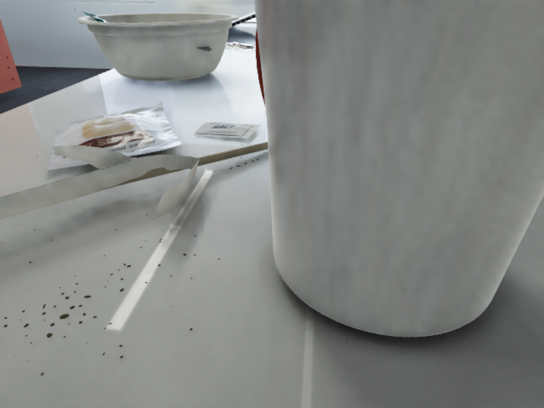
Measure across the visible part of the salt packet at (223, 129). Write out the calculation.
Actual size ≈ 3.9 cm
Edges: (198, 128), (254, 131)
Size in the image = √((254 - 198)² + (131 - 128)²) = 56 px
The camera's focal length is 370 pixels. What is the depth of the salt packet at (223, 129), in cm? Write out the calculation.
Distance = focal length × actual size / size in the image = 370 × 3.9 / 56 = 25.8 cm
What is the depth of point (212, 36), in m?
0.35
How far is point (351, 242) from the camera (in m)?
0.09
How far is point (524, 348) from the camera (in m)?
0.10
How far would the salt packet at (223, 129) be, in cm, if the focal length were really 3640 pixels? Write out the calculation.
Distance = focal length × actual size / size in the image = 3640 × 3.9 / 56 = 253.5 cm
